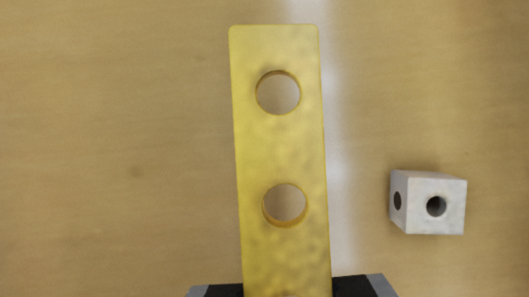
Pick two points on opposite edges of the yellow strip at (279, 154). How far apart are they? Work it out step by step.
True span ≈ 7.2 cm
Edge pixels: (272, 24), (287, 296)
Apparent span = √((287 − 272)² + (296 − 24)²) = 272 px
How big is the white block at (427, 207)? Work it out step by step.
True span ≈ 3.6 cm
Edge pixels: (426, 234), (429, 171)
Apparent span = √((429 − 426)² + (234 − 171)²) = 63 px
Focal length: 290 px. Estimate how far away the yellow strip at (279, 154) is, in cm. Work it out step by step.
Depth = focal length × true span / apparent span = 290 × 7.2 / 272 = 7.7 cm
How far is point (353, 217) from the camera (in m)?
0.173
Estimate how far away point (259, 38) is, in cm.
7.4
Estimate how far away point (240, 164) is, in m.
0.075
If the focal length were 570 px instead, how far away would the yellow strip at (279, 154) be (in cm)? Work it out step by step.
Depth = focal length × true span / apparent span = 570 × 7.2 / 272 = 15.1 cm
